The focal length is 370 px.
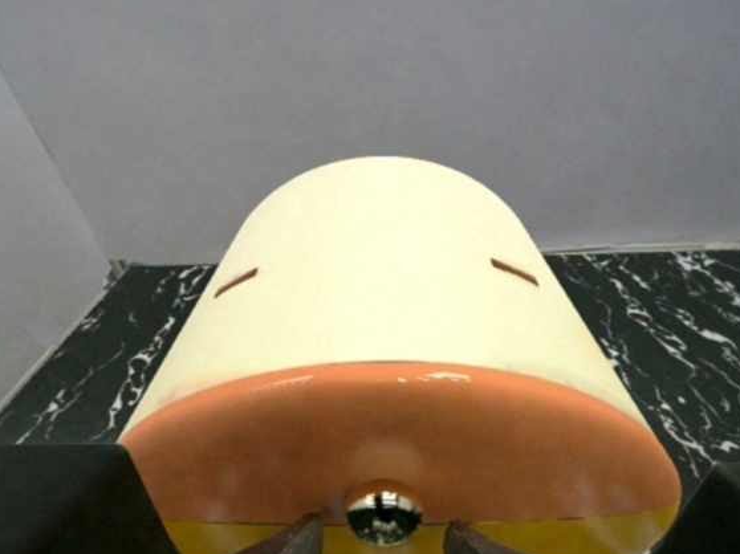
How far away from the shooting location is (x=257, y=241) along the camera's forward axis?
0.177 meters

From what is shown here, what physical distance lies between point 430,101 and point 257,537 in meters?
0.465

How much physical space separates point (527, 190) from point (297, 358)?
1.739ft

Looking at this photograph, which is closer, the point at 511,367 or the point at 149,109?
the point at 511,367

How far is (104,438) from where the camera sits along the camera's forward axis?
0.357 meters

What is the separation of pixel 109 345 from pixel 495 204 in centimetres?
47.0

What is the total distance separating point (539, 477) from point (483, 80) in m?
0.457

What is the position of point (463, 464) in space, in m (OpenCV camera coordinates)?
(0.027, 0.055, 0.108)

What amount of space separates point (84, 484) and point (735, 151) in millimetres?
743

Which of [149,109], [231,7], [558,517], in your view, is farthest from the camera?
[149,109]

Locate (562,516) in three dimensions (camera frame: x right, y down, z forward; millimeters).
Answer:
(68, 84, 129)

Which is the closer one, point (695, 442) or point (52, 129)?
point (695, 442)

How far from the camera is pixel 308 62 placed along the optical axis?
0.432m

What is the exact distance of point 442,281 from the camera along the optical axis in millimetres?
127

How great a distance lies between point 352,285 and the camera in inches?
4.92

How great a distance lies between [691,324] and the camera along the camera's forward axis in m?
0.444

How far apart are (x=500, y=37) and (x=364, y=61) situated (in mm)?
158

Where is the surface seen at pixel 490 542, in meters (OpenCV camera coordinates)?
(0.030, 0.066, 0.092)

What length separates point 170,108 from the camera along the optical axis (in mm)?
464

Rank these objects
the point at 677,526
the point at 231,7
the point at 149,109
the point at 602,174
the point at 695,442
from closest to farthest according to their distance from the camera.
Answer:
the point at 677,526 → the point at 695,442 → the point at 231,7 → the point at 149,109 → the point at 602,174

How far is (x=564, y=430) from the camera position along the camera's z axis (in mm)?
101

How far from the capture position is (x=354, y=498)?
10.5cm

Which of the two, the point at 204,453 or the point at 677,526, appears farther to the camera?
the point at 204,453
